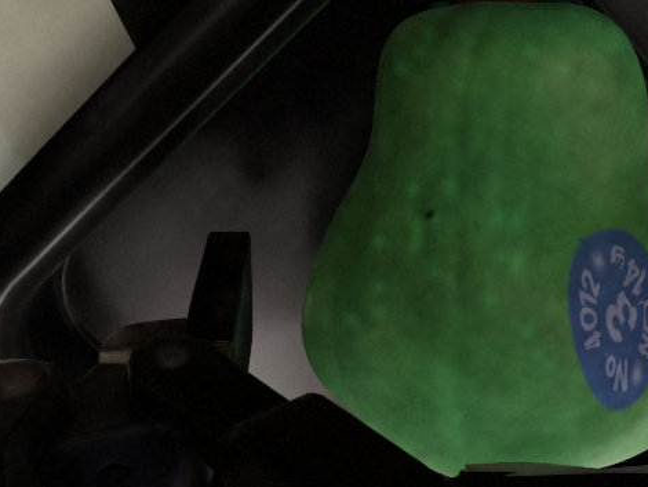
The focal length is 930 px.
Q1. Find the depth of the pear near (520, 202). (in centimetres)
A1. 13.6 centimetres, roughly.

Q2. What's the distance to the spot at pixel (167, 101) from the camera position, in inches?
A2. I'd estimate 6.0 inches.

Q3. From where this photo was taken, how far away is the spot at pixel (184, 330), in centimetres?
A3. 13.1 centimetres.

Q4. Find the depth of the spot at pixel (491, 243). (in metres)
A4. 0.133 metres.

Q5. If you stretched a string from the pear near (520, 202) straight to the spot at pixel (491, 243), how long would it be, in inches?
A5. They're about 0.3 inches apart.

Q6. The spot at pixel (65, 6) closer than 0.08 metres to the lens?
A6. no

